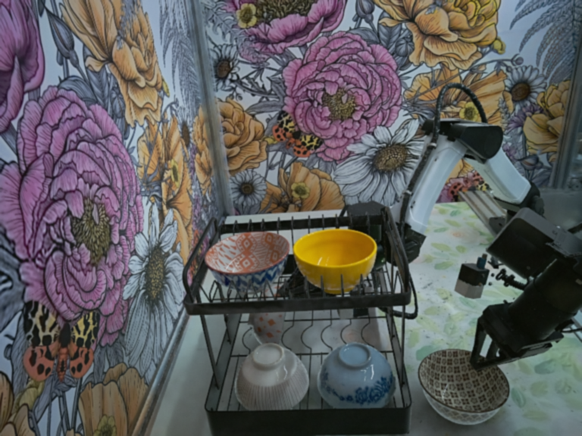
### When you look at this picture and think about how far things are from the camera, which would you say is nearer, pixel [50, 154] or pixel [89, 28]?
Pixel [50, 154]

### the depth at the black dish rack located at [355, 423]?
~577 mm

### What's the depth of the striped bowl located at [274, 373] in this frame?
~629 mm

### how far away is pixel [436, 382] from the camera in this shot
~654 mm

### Is it more than 1600 mm from the camera to pixel [411, 185]?
No

### Work out how far pixel [172, 327] is from the camera's viewpoint.
~880 mm

